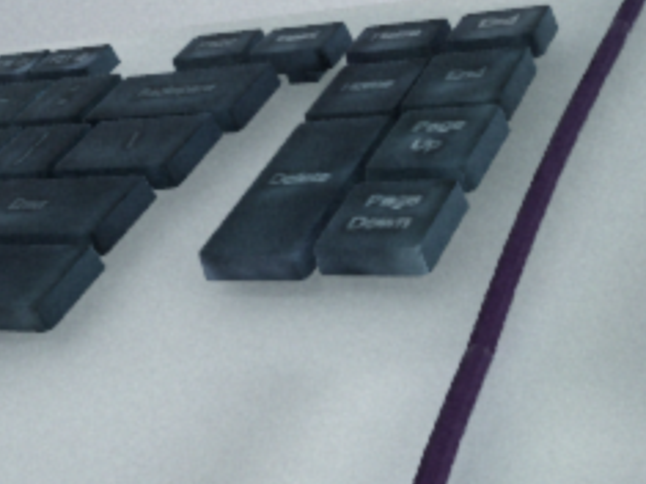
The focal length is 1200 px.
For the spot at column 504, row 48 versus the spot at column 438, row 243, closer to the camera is the spot at column 438, row 243.
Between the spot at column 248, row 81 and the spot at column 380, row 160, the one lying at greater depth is the spot at column 248, row 81.
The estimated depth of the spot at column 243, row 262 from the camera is 156 millimetres.
